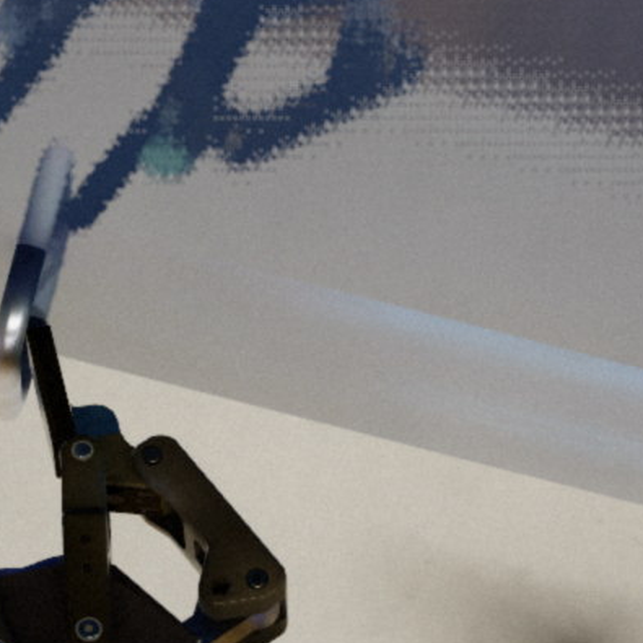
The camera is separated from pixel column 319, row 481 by 201 cm.
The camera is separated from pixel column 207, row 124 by 110 cm.
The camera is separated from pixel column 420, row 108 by 103 cm.
